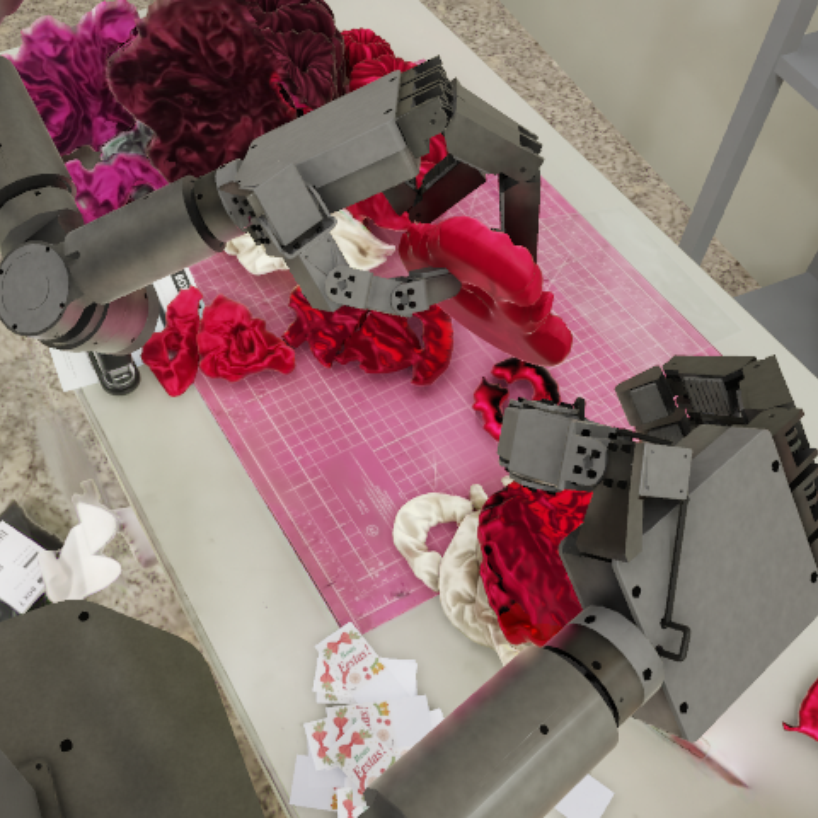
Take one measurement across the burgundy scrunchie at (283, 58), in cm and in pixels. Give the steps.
Physical span ≈ 8.6 cm
Edges: (250, 77), (337, 71)
Apparent span = √((337 − 250)² + (77 − 71)²) = 87 px
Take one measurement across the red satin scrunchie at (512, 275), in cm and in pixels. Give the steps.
Physical span ≈ 11.5 cm
Edges: (412, 222), (570, 348)
Apparent span = √((570 − 412)² + (348 − 222)²) = 202 px
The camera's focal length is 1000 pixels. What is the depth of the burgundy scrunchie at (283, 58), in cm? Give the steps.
Depth = focal length × physical span ÷ apparent span = 1000 × 8.6 ÷ 87 = 98.9 cm
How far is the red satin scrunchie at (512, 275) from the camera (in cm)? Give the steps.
Depth = focal length × physical span ÷ apparent span = 1000 × 11.5 ÷ 202 = 56.9 cm
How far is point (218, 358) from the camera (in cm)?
91.6
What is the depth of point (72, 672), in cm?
109.0
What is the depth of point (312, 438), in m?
0.89
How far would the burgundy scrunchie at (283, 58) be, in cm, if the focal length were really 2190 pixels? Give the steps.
Depth = focal length × physical span ÷ apparent span = 2190 × 8.6 ÷ 87 = 216.5 cm
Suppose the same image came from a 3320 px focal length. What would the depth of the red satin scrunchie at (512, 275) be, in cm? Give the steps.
Depth = focal length × physical span ÷ apparent span = 3320 × 11.5 ÷ 202 = 189.0 cm
